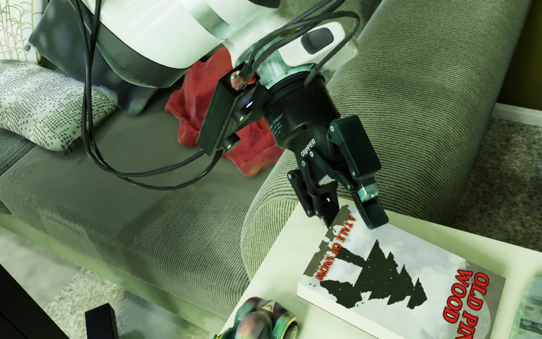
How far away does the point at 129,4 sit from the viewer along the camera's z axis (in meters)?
0.475

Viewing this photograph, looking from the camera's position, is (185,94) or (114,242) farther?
(185,94)

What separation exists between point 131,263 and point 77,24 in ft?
2.318

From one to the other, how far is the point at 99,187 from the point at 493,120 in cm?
131.5

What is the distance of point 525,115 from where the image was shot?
1693 mm

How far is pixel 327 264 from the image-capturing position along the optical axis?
18.74 inches

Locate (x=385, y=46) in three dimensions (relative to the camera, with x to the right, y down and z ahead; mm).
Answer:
(215, -229, 939)

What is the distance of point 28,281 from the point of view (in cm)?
157.1

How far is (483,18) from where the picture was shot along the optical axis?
0.955 meters

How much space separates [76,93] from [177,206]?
1.708 feet

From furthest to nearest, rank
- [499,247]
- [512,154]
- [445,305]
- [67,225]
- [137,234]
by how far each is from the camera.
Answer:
1. [512,154]
2. [67,225]
3. [137,234]
4. [499,247]
5. [445,305]

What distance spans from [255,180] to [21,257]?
0.943 m

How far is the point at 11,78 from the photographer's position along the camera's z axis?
1498 millimetres

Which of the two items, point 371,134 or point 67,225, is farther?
point 67,225

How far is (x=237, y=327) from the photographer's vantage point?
0.489 metres

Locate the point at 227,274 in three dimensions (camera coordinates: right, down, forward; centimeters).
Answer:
(-8.8, 21.4, 102.4)

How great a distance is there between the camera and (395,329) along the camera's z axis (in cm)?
43.9

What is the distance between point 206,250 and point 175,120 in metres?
0.469

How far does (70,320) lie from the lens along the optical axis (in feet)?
4.717

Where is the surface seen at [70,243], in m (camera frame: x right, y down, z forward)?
(-0.517, 0.190, 1.298)

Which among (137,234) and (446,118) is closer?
(446,118)

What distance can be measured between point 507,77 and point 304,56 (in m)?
1.375

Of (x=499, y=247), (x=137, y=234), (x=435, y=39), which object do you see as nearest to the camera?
(x=499, y=247)
